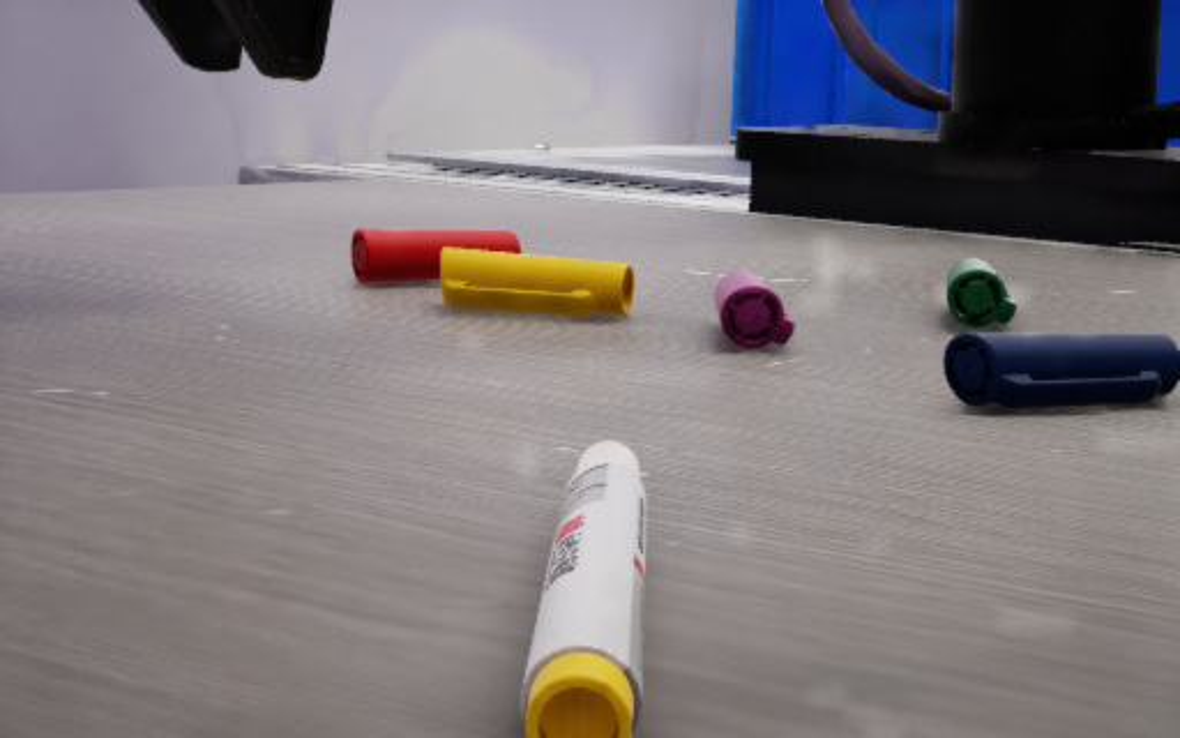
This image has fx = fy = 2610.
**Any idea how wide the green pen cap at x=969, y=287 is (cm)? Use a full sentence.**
Side to side, the width of the green pen cap at x=969, y=287 is about 1.3 cm.

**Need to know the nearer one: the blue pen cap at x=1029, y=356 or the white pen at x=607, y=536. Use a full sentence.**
In the depth comparison of the blue pen cap at x=1029, y=356 and the white pen at x=607, y=536, the closer one is the white pen.

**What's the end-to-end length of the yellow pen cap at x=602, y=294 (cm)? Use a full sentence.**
The longest side of the yellow pen cap at x=602, y=294 is approximately 4.0 cm.

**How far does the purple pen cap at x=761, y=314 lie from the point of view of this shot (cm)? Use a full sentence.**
From the lens, the purple pen cap at x=761, y=314 is about 49.6 cm away.

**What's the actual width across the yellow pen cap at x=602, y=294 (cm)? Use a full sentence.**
The width across the yellow pen cap at x=602, y=294 works out to 1.2 cm.

